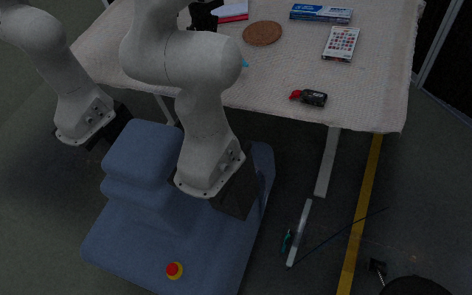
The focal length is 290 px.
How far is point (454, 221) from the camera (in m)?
1.315
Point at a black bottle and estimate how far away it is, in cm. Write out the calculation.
Pixel: (321, 99)
Edges: (300, 95), (326, 100)
Size in the image = √((326 - 300)² + (100 - 95)²) = 26 px
True size ≈ 8.1 cm
Distance = focal length · true size / size in the image = 290 · 8.1 / 26 = 90.3 cm
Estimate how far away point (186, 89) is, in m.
0.571
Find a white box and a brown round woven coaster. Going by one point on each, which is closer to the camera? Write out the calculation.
White box: pixel (341, 48), depth ≈ 100.8 cm
Brown round woven coaster: pixel (258, 38), depth ≈ 112.9 cm
Comparison: 100.8 < 112.9
Closer: white box
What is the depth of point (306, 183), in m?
1.538
